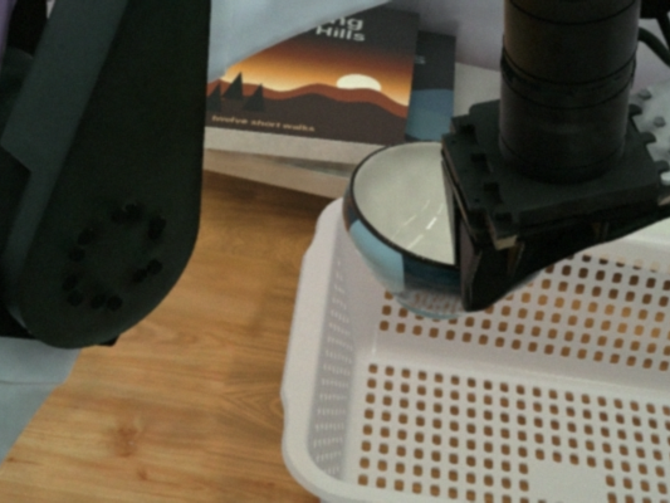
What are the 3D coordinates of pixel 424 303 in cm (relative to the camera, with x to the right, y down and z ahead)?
(4.7, 2.7, 72.0)

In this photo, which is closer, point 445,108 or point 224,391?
point 224,391

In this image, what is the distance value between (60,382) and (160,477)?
15.40 inches

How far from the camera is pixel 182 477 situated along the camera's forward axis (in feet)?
2.659

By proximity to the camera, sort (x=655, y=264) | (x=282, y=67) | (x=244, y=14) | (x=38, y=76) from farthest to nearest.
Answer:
(x=282, y=67) → (x=655, y=264) → (x=244, y=14) → (x=38, y=76)

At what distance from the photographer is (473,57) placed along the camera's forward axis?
3.734ft

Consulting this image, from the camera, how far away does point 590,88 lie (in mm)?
576

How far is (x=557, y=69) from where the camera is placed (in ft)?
1.869

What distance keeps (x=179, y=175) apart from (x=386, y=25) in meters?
0.709

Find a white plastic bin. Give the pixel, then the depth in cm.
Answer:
(333, 366), 80.6 cm

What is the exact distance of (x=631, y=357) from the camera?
3.101 ft

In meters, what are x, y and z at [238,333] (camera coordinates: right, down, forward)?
(-0.064, 0.055, 0.917)

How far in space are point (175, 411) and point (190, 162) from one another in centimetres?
47.6

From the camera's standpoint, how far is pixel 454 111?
1.052 m

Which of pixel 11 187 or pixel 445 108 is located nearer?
pixel 11 187

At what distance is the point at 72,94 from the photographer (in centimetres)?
36.0

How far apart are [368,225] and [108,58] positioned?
0.363 meters

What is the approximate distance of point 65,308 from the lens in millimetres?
392
